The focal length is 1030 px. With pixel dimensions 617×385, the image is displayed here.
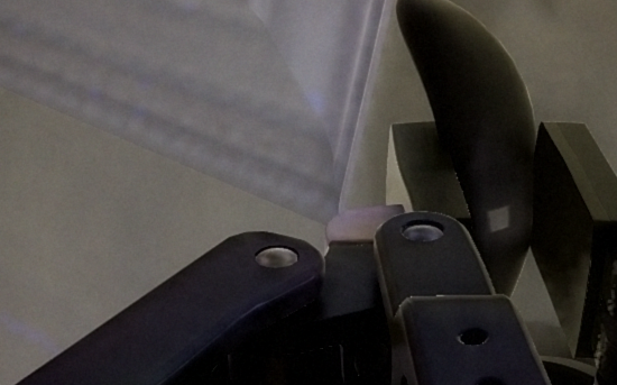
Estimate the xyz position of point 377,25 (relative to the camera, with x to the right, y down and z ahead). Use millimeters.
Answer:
(16, -40, 250)

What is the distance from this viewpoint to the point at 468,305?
4.04 inches

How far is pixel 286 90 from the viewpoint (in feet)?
0.900

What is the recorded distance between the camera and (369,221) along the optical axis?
141mm

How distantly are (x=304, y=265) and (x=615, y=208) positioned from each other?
0.046 meters

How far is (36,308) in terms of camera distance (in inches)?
13.37

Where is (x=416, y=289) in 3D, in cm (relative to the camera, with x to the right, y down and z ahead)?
(1.2, 1.1, 11.3)

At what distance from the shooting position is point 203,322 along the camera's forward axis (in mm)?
107

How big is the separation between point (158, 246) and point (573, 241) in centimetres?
17.1

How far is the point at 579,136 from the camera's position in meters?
0.161

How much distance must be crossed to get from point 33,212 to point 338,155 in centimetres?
12.8

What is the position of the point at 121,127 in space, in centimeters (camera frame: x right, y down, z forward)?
(-5.6, -1.9, 31.0)

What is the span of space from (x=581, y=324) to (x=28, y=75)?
0.251 meters

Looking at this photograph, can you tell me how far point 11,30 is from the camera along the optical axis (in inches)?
14.27

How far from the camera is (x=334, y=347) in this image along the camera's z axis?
0.124m

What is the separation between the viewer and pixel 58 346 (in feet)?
1.088
